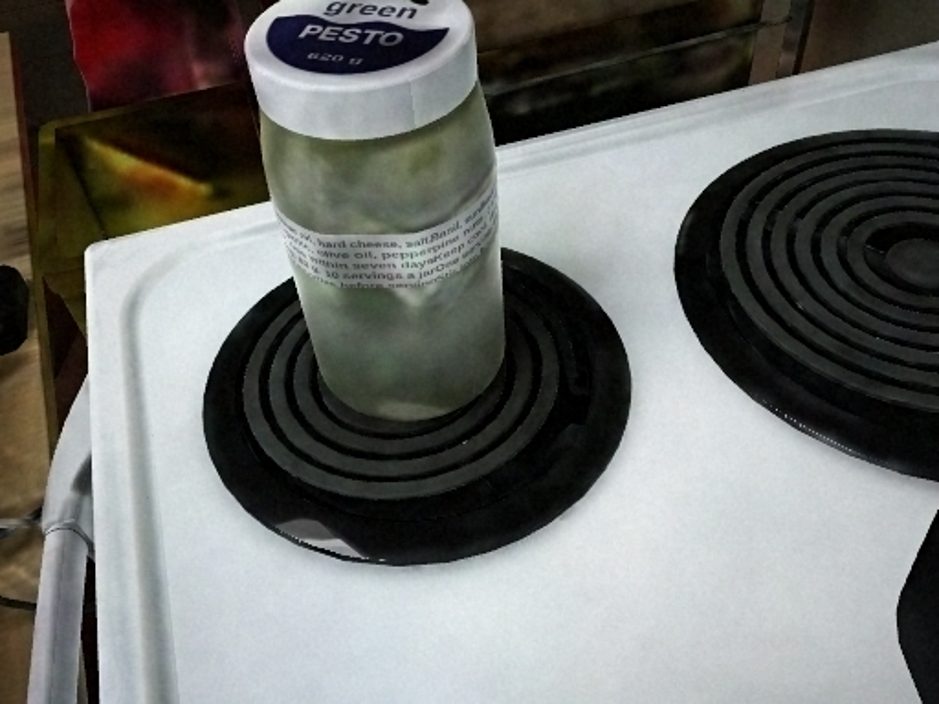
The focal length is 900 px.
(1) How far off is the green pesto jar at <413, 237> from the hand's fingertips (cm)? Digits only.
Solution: 22.4
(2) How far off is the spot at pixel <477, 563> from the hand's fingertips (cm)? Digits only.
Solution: 27.3
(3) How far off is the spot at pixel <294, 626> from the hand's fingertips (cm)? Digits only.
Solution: 27.3
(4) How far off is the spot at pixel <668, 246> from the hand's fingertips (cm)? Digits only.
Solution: 39.8
